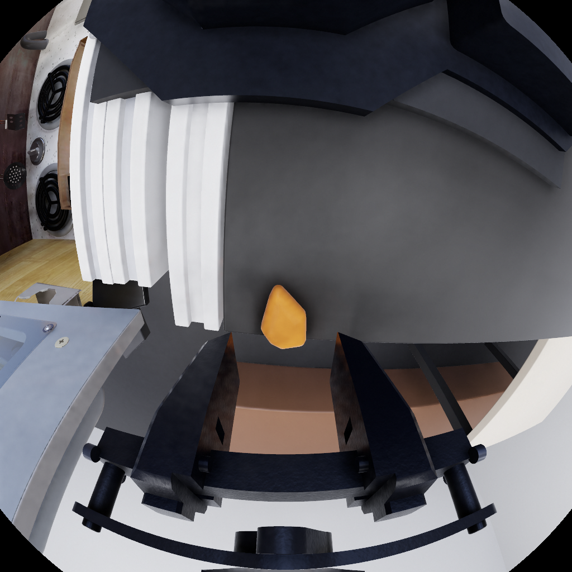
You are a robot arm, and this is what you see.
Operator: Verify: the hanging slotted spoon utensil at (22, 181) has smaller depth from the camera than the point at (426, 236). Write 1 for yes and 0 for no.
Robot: 0
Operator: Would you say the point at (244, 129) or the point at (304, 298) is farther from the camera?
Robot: The point at (304, 298)
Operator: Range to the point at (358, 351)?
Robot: Around 7.0 cm
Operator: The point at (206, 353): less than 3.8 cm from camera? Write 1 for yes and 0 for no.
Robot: 0
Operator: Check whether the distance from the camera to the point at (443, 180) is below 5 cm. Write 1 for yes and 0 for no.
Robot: 0
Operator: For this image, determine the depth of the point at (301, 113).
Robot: Around 6.6 cm
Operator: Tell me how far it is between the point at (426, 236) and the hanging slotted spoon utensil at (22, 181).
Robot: Around 55.6 cm
